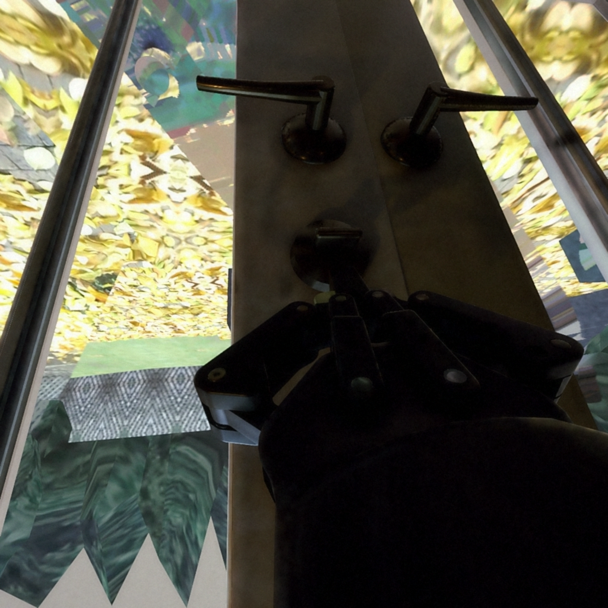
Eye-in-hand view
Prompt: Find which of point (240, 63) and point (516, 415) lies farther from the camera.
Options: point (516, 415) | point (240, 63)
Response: point (240, 63)

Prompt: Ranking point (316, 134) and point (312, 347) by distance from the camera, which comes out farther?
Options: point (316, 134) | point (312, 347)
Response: point (316, 134)

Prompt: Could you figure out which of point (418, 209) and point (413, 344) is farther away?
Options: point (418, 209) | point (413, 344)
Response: point (418, 209)

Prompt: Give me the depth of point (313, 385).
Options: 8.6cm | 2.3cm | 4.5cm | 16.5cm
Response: 8.6cm

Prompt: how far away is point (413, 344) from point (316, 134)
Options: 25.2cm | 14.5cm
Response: 25.2cm

